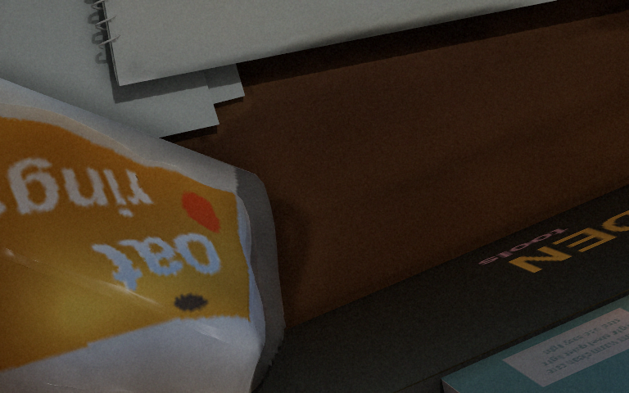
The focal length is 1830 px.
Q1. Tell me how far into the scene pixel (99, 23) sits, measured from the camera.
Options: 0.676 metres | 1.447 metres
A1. 0.676 metres

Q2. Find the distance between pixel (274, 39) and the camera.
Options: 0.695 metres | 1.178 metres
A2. 0.695 metres

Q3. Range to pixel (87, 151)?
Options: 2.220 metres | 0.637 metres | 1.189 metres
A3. 0.637 metres

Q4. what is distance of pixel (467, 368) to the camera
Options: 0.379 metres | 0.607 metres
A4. 0.607 metres

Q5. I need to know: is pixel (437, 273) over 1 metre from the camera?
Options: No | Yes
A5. No

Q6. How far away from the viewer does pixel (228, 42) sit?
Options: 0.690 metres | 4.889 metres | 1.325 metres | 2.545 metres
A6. 0.690 metres

